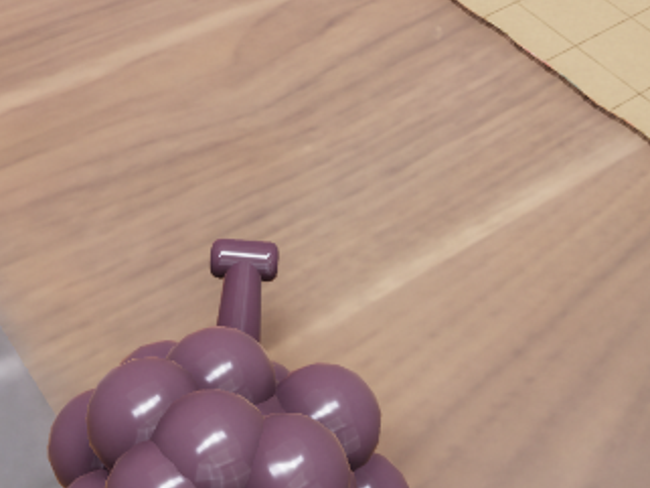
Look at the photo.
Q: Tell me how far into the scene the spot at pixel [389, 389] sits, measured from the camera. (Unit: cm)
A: ~23.9 centimeters.
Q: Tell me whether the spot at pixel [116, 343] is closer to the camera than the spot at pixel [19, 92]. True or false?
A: True.
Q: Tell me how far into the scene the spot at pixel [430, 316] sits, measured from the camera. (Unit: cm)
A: ~25.3 centimeters.
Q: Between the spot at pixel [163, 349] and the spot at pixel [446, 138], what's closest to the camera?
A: The spot at pixel [163, 349].
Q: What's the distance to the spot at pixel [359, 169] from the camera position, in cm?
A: ~28.2 centimeters.
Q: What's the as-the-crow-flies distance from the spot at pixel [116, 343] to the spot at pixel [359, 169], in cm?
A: ~8.2 centimeters.
